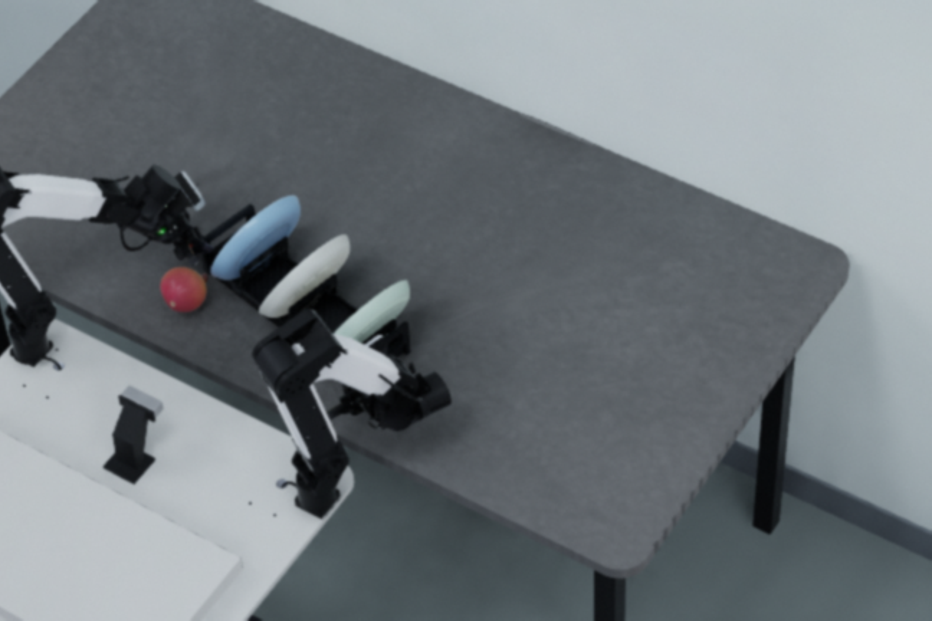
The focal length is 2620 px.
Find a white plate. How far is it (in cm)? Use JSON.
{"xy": [311, 266], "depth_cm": 432.5}
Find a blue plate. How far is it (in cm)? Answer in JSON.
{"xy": [271, 224], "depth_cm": 440.0}
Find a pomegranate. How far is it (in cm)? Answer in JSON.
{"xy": [189, 298], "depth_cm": 446.2}
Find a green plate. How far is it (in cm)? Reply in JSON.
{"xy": [368, 318], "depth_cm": 425.5}
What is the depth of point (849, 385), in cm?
476.9
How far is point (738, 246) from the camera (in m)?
4.528
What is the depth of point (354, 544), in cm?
508.9
